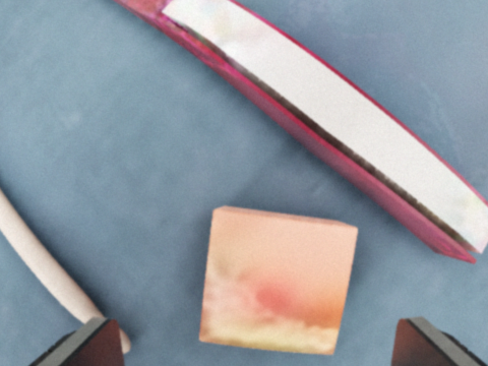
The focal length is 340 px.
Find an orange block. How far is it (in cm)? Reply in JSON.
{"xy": [297, 258], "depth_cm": 13.0}
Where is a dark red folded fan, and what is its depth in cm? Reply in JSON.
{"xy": [302, 89], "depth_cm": 13.8}
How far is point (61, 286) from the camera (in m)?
0.156
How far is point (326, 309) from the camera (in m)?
0.131
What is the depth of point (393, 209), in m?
0.151
